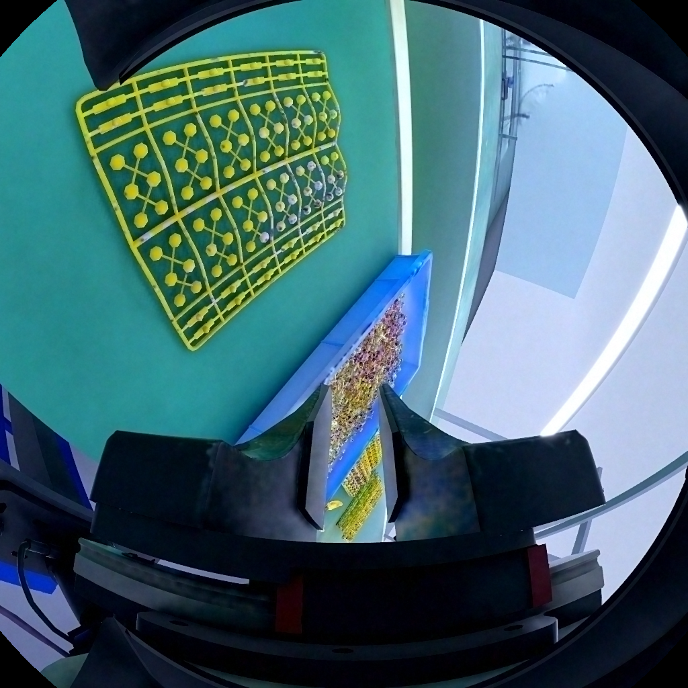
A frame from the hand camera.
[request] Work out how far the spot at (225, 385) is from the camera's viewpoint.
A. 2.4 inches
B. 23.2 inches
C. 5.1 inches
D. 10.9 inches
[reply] D.
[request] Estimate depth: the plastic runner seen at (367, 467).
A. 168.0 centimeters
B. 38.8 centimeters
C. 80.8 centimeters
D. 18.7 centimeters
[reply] C.
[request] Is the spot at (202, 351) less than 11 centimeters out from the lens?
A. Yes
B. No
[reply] B.
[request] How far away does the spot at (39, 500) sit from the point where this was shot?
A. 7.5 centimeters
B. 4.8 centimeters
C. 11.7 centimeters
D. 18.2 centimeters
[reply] C.
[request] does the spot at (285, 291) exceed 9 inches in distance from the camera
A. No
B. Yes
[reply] B.
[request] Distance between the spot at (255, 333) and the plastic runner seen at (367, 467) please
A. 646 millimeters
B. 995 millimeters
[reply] A.
